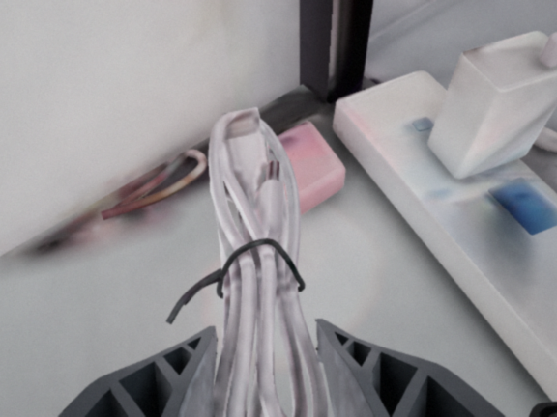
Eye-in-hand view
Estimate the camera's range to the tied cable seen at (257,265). Around 125 millimetres.
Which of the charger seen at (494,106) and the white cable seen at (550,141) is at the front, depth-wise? The charger.
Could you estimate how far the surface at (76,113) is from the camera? Around 249 millimetres.
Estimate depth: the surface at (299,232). Around 141 millimetres.
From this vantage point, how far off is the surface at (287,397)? Around 219 millimetres.
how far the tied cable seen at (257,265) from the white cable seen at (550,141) Around 239 millimetres.
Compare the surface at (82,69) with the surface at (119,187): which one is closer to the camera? The surface at (82,69).
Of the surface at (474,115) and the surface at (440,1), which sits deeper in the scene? The surface at (440,1).
